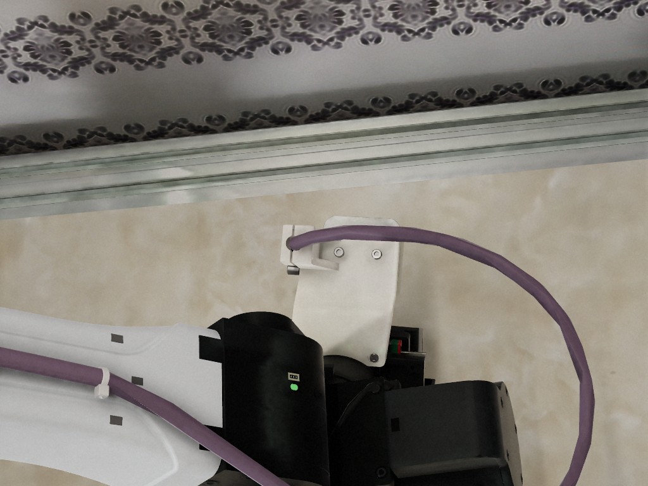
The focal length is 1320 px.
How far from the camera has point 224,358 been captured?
54.1 cm

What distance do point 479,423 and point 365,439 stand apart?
51mm

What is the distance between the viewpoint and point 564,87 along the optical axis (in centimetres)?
92.8

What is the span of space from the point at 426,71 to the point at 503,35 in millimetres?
62

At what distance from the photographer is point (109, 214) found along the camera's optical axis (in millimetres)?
879

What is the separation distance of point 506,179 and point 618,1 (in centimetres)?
13.3

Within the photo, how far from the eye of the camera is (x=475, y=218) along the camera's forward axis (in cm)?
84.3

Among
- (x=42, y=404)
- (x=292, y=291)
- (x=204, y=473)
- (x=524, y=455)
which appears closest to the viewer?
(x=42, y=404)

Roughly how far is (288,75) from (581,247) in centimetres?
23.2

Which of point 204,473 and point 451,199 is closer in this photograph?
point 204,473

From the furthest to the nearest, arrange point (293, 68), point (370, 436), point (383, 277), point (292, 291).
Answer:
point (293, 68) > point (292, 291) > point (383, 277) > point (370, 436)

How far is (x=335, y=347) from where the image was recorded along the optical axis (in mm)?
697

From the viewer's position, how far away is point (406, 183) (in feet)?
2.824

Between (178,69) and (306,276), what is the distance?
0.251 m

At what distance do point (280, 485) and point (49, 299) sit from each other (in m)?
0.380

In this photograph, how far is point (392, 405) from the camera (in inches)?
23.37

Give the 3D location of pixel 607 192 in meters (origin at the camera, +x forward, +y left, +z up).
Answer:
(0.839, -0.180, 0.032)

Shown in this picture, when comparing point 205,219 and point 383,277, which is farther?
point 205,219

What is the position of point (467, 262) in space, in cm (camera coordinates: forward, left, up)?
(83.0, -9.0, -1.2)

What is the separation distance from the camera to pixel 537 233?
0.833 meters

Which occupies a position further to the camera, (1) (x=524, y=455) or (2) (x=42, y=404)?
(1) (x=524, y=455)

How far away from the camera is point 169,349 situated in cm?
52.8

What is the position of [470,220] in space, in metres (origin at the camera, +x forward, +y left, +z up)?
(0.843, -0.093, 0.014)
